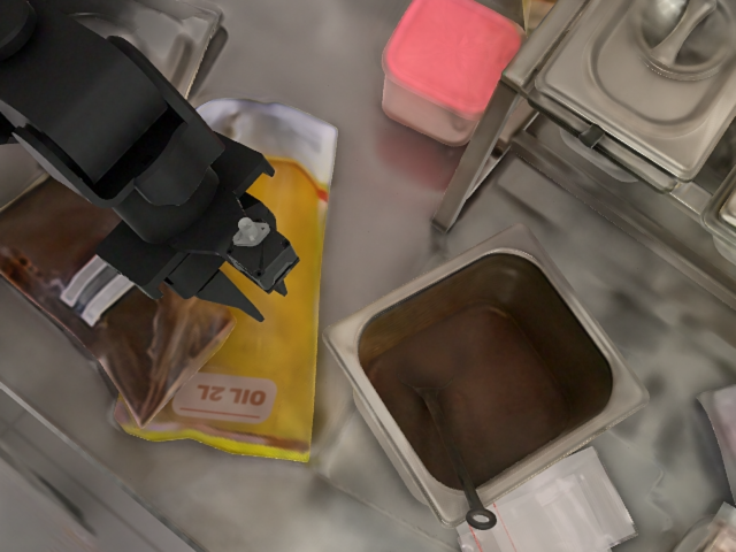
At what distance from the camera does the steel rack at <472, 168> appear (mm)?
About 799 mm
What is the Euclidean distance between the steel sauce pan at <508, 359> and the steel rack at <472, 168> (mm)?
About 150 mm
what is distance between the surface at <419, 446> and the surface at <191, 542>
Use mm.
About 178 mm
